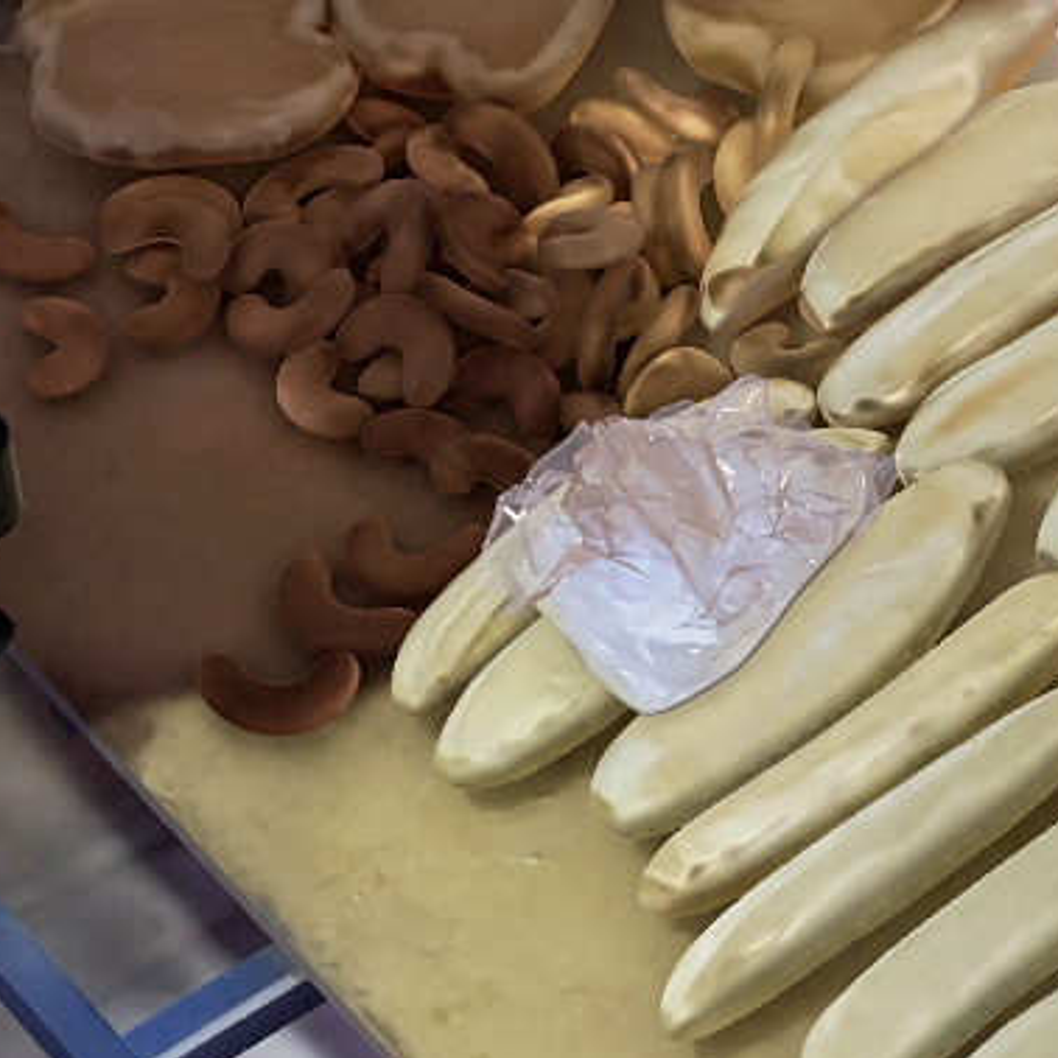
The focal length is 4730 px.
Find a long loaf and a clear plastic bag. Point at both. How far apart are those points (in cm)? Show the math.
Long loaf: pixel (981, 955), depth ~ 263.8 cm
Clear plastic bag: pixel (647, 488), depth ~ 276.1 cm
Difference across the image ~ 31.5 cm
Depth difference = 276.1 - 263.8 = 12.3 cm
Straight-line distance = sqrt(difference across the image**2 + depth difference**2) = sqrt(31.5**2 + 12.3**2) = 33.8 cm
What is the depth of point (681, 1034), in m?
2.641
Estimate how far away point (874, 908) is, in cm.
269.0
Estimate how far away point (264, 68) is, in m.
3.148
